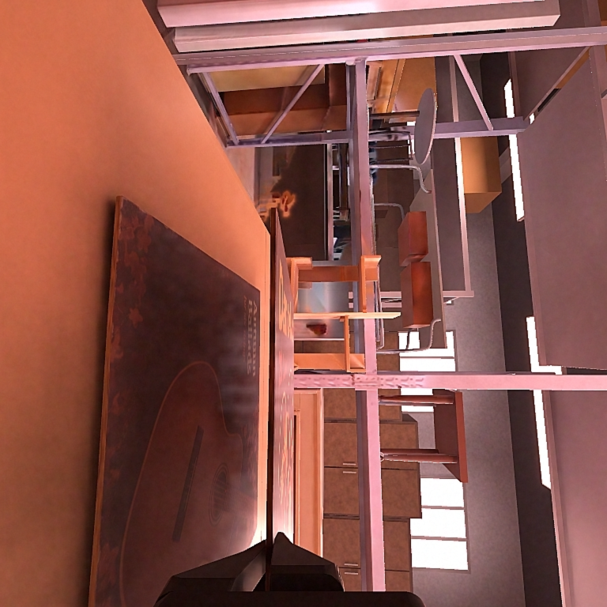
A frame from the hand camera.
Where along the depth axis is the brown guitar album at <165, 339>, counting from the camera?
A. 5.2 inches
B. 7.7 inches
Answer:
B
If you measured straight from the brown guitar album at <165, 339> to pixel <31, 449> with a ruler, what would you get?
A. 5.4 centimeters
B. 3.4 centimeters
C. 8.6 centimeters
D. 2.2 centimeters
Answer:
C
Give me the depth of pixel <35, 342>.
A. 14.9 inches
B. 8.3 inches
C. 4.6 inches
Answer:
C
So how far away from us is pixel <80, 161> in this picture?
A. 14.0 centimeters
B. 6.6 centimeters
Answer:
A
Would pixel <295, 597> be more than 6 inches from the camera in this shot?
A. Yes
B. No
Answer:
B
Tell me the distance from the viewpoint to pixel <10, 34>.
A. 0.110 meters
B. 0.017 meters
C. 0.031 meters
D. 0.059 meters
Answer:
A
